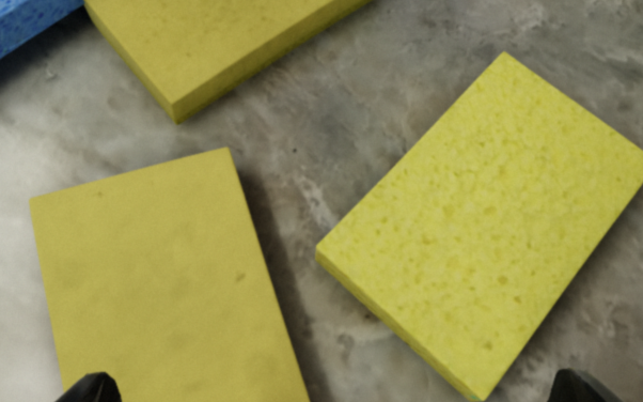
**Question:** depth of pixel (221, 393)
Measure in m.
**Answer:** 0.165 m

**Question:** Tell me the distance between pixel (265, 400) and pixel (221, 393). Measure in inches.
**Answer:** 0.5 in

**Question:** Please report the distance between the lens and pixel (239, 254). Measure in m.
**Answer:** 0.182 m

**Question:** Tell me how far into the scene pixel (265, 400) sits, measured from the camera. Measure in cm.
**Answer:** 16.5 cm

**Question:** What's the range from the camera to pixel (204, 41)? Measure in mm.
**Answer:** 216 mm

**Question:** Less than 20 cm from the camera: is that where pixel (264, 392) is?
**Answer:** yep

